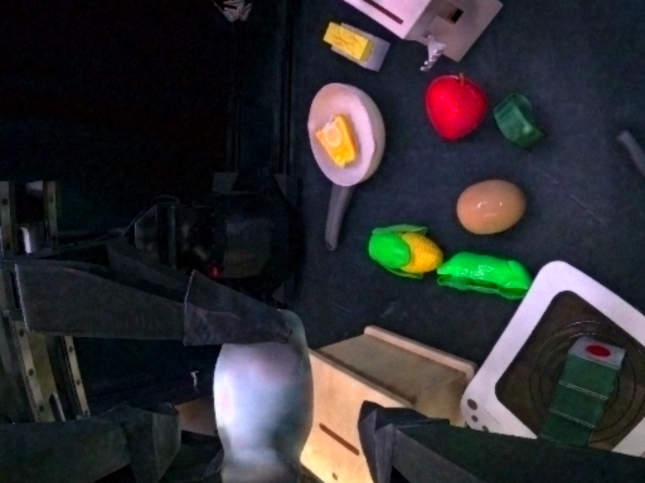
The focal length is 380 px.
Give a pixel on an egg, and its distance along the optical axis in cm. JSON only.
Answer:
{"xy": [499, 203], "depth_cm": 26.5}

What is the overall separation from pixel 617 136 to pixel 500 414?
23.8cm

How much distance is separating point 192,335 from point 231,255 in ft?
1.36

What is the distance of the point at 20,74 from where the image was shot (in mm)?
416

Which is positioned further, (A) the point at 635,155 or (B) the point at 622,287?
(B) the point at 622,287

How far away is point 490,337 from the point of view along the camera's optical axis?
0.32 meters

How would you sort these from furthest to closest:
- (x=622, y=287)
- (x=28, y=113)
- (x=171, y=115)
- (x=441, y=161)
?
(x=171, y=115) → (x=28, y=113) → (x=441, y=161) → (x=622, y=287)

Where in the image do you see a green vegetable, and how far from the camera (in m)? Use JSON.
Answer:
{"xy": [515, 278], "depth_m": 0.270}

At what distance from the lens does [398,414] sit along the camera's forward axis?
0.08 meters

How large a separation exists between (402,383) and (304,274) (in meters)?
0.26

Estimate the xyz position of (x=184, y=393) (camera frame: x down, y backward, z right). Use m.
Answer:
(0.319, -0.712, -0.288)

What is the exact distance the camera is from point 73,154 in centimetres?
53.5

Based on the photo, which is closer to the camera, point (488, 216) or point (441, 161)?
point (488, 216)

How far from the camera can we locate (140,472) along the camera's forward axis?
0.223 ft

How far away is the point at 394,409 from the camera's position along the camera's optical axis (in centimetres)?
8.0

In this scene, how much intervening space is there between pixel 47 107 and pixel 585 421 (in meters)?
0.75

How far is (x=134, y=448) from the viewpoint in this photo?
67mm

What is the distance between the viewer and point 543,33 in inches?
9.66

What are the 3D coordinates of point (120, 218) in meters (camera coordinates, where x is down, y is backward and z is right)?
(-0.045, -0.619, -0.367)
